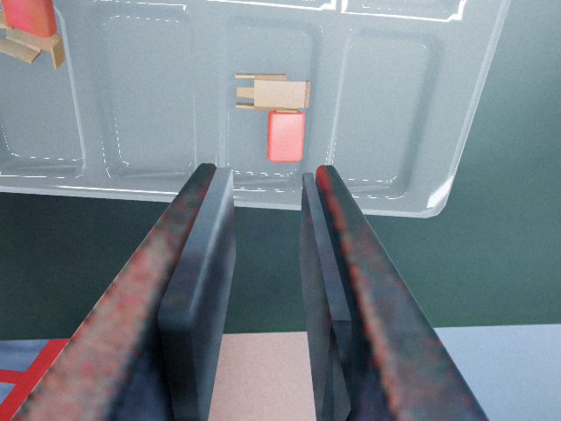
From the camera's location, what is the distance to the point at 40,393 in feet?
0.089

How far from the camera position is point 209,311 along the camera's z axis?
4.8cm

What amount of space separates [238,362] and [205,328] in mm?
409

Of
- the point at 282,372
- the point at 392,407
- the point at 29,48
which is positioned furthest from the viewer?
the point at 282,372

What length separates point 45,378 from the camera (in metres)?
0.028

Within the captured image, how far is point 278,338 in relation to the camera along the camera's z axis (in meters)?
0.461

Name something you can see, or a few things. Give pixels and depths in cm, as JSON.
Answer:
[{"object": "red sleeve", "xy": [281, 141], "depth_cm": 8.1}]

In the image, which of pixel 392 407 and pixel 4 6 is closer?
pixel 392 407

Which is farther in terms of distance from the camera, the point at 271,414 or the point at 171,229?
the point at 271,414

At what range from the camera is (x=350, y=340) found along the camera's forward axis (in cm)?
3.7

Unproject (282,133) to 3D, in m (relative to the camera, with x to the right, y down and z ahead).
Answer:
(0.000, -0.017, 0.080)

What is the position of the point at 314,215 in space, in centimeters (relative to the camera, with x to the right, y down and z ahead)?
(0.5, 0.1, 5.7)

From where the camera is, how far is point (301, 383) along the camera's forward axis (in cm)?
42.3

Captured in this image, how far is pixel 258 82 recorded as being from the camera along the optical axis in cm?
7.5

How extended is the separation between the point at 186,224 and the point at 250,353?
1.362 ft

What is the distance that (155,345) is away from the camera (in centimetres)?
3.6

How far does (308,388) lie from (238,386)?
8.7 centimetres

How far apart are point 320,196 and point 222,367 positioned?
403 mm
